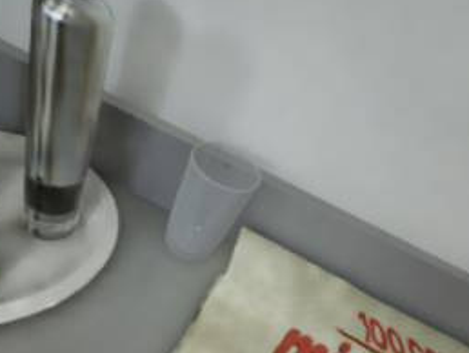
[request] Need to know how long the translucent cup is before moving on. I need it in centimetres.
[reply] 13.0 centimetres.
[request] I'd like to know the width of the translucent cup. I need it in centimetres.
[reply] 6.3 centimetres.
